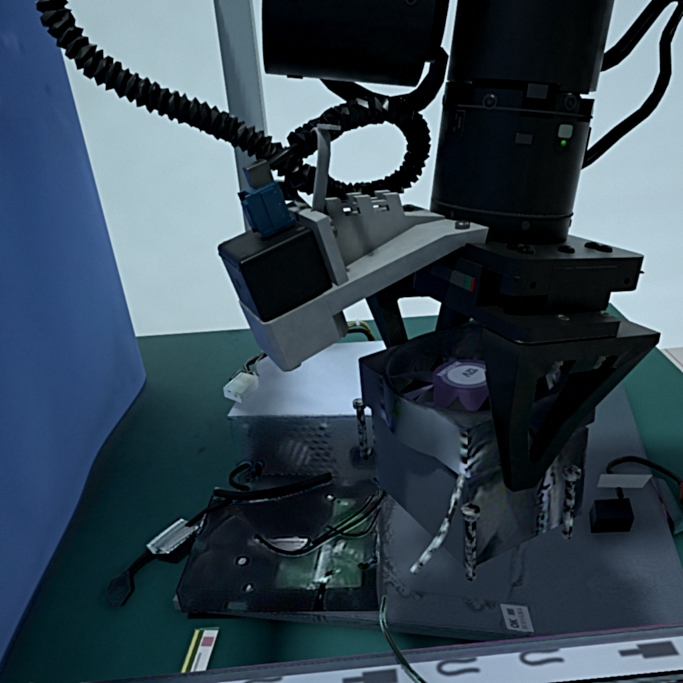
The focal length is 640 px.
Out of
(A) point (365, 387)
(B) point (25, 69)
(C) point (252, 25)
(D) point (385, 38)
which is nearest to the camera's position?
(D) point (385, 38)

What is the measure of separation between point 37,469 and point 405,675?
418 mm

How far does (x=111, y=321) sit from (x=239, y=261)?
583mm

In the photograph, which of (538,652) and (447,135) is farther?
(447,135)

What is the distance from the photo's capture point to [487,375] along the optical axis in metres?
0.236

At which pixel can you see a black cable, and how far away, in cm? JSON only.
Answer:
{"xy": [171, 540], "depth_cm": 52.2}

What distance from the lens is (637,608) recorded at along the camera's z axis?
1.387 feet

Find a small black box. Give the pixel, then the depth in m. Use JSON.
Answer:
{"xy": [609, 518], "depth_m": 0.483}

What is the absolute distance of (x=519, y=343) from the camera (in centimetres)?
21.4

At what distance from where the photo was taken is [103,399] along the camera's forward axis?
70.9 cm

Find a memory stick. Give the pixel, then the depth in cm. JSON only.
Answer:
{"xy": [207, 643], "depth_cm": 44.4}

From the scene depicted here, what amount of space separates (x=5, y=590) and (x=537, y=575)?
38.4 cm

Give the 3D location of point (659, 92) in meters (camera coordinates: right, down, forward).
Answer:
(0.128, -0.100, 0.258)

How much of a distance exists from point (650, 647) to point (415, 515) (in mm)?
112

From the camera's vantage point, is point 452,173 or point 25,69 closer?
point 452,173

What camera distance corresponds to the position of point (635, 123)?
0.266 m

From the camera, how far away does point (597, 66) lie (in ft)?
0.757

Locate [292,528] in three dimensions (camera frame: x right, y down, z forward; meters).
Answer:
(-0.038, 0.146, 0.501)

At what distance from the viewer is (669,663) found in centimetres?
21.6

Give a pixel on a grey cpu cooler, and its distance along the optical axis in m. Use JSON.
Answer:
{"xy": [415, 440], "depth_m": 0.271}

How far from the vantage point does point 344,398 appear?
55.4 cm
